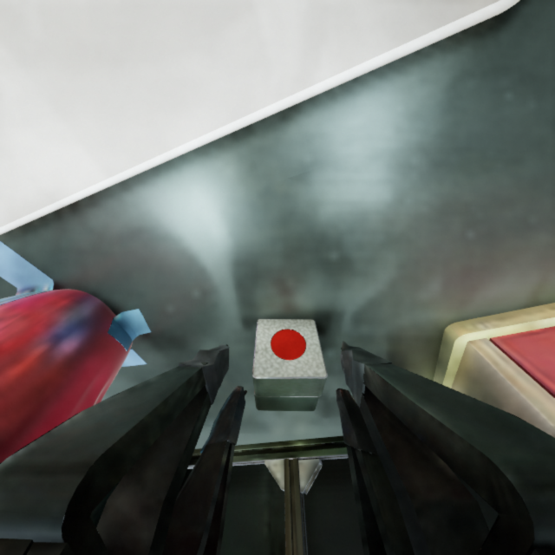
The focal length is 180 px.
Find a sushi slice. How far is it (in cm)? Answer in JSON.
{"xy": [289, 362], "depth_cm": 9.4}
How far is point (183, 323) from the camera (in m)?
0.123
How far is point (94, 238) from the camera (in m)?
0.089
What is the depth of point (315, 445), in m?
0.257
